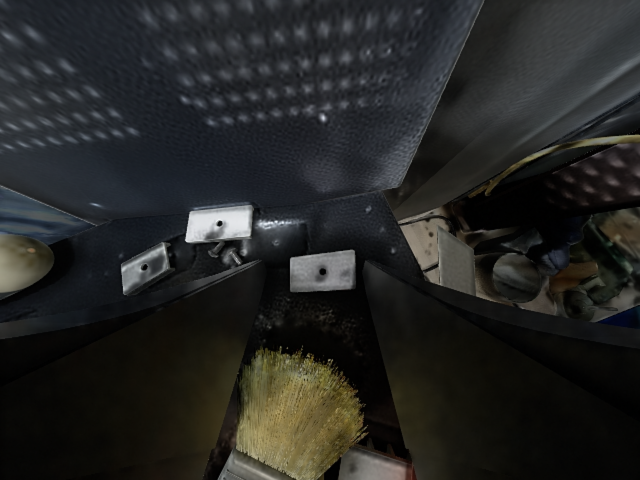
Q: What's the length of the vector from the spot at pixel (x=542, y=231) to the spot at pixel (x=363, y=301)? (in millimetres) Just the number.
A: 550
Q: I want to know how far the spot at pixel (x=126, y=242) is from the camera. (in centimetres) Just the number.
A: 11.5
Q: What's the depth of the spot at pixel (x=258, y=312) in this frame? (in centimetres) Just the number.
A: 10.7
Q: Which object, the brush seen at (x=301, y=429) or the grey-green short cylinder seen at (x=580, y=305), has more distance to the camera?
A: grey-green short cylinder
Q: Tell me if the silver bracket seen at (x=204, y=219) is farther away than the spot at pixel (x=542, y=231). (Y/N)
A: N.
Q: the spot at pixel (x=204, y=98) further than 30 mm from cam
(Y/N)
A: Y.
